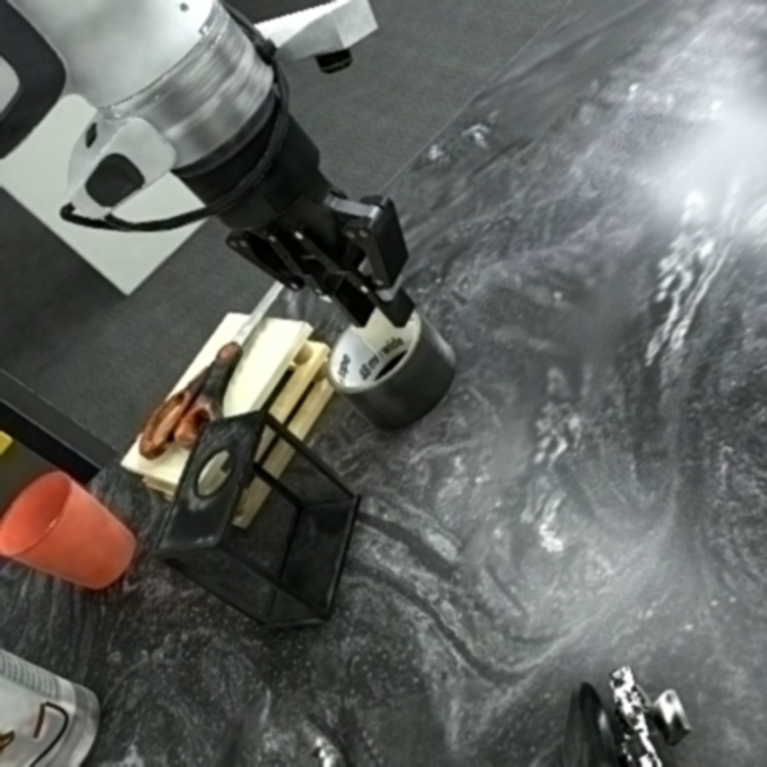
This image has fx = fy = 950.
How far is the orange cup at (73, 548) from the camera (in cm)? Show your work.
Actual span ≈ 10.1 cm
Edge pixels: (16, 498), (111, 582)
Span in pixels = √((111 − 16)² + (582 − 498)²) = 127 px
Distance = focal length × actual span / span in pixels = 950 × 10.1 / 127 = 75.6 cm
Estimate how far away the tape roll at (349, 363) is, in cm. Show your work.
Actual span ≈ 8.5 cm
Edge pixels: (351, 406), (432, 326)
Span in pixels = √((432 − 351)² + (406 − 326)²) = 114 px
Distance = focal length × actual span / span in pixels = 950 × 8.5 / 114 = 70.8 cm
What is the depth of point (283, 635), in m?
0.648
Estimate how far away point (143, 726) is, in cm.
66.0
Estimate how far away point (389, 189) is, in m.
0.939
